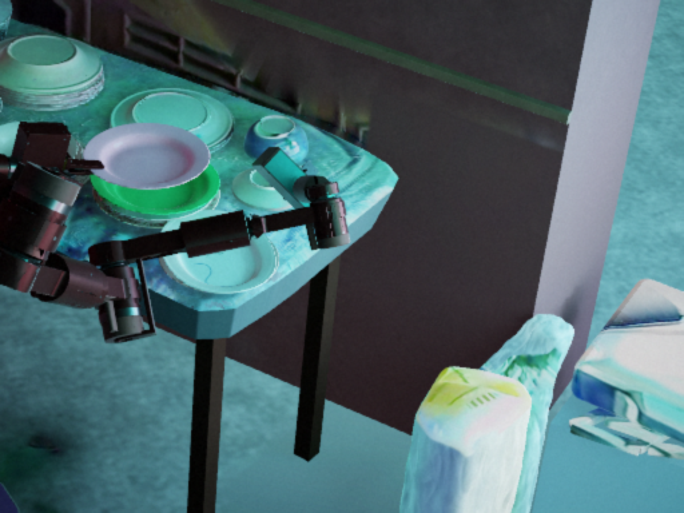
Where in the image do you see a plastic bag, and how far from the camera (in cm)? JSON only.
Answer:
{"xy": [456, 444], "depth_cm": 341.9}

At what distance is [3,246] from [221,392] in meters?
0.979

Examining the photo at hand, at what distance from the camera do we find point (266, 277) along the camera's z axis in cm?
322.2

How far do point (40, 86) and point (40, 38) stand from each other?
150 mm

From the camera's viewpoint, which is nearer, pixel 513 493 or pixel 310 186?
pixel 310 186

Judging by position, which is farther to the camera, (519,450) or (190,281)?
(519,450)

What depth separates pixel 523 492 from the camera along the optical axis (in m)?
3.736

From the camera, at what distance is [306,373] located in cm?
382.1

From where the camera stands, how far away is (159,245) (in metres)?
2.948

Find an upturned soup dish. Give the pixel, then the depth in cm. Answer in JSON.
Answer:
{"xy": [47, 66], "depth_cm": 369.0}

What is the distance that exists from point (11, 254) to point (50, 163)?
722mm

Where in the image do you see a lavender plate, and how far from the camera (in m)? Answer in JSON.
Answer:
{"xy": [132, 151], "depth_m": 3.430}

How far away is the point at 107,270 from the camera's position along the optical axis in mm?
2924

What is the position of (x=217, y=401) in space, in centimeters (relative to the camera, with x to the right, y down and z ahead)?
(-23.6, 27.4, 347.4)

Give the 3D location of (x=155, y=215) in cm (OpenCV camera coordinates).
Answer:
(-34.0, -7.4, 335.5)

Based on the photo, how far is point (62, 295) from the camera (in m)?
2.706

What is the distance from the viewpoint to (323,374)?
12.563 ft

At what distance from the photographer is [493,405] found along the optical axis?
3.479m

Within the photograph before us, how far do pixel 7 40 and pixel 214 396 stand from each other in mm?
918

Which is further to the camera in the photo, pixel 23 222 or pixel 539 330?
pixel 539 330
